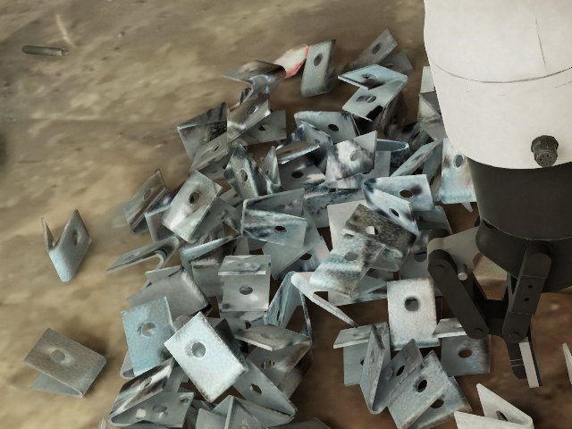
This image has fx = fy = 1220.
Which is the closer of the two, the point at <79, 234> or the point at <536, 97>?
=> point at <536, 97>
Could you estimate how far the point at <373, 391> is from the camera, in cm? Number only.
=> 68.3
Looking at this photo, what's the depth of the open bracket at <318, 77>, in cm? Number only.
=> 91.9
How far from the camera would you say the point at <308, 326> is, in cm? Number only.
=> 74.1
